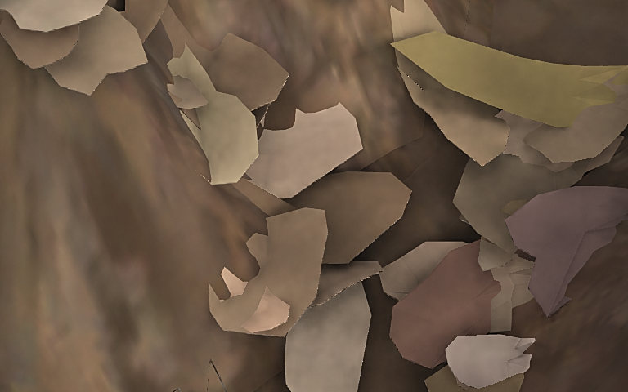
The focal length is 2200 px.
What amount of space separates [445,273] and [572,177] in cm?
3.8

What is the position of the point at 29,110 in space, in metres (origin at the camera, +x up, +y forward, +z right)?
(0.016, 0.417, -0.054)

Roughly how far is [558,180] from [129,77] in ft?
0.34

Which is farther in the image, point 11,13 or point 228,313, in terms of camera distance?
point 228,313

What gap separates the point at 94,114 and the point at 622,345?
10.9cm

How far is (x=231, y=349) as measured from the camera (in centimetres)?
44.7

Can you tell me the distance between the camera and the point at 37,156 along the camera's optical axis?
0.42 meters

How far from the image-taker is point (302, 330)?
45.2 cm

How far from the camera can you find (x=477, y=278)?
0.46m

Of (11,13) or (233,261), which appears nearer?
(11,13)

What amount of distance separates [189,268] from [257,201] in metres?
0.03

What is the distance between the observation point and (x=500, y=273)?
1.497ft

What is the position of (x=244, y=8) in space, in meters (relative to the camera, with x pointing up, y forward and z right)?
(0.040, 0.464, -0.015)

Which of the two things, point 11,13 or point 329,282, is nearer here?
point 11,13

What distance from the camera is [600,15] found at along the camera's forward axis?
508 mm

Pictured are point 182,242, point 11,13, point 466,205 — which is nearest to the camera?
point 11,13

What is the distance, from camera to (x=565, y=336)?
0.43 meters

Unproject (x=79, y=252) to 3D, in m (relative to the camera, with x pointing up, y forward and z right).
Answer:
(-0.011, 0.432, -0.046)

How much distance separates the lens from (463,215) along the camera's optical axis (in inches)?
18.15

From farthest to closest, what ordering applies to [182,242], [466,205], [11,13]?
[466,205] > [182,242] > [11,13]

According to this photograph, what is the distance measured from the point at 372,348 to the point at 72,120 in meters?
0.09

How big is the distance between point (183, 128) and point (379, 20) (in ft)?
0.20

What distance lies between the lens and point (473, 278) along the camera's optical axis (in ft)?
1.50
